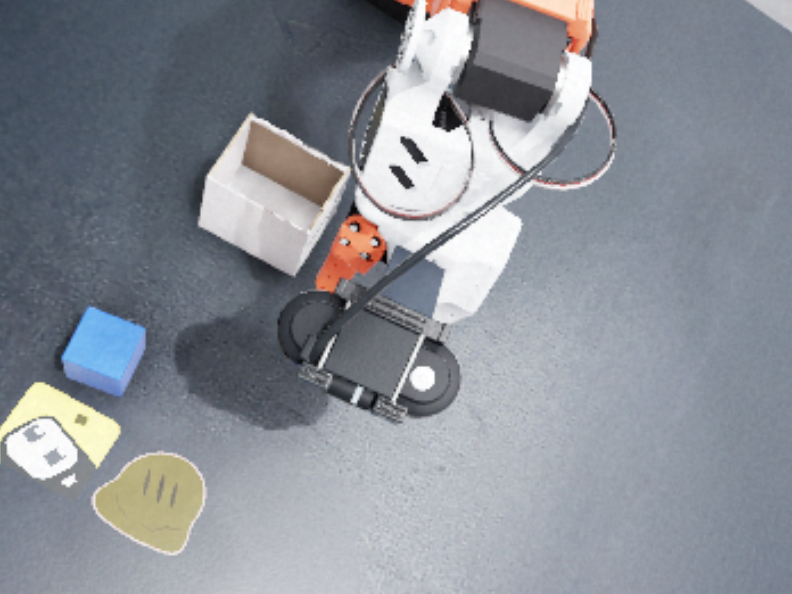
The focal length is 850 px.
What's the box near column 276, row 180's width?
69 mm

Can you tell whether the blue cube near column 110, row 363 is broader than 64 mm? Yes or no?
No

